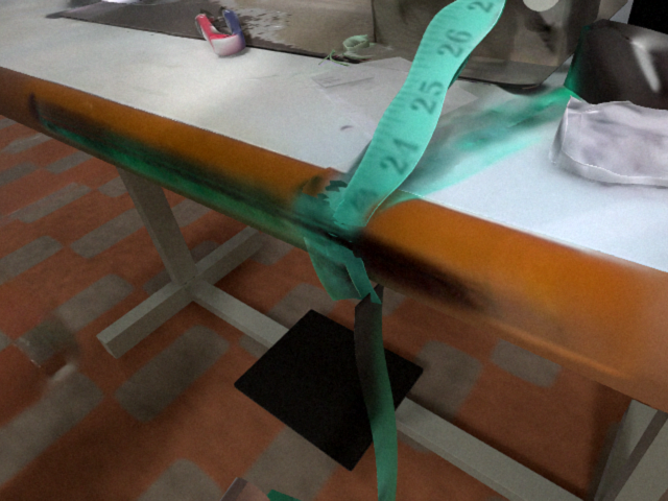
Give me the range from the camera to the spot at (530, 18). 8 inches.
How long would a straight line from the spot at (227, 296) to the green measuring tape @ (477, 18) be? 41 inches.
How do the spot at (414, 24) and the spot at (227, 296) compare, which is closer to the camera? The spot at (414, 24).
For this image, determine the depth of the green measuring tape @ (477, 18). 7 inches.
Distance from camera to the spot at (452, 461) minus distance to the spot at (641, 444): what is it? 11 inches.
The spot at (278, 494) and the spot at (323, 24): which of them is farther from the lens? The spot at (278, 494).
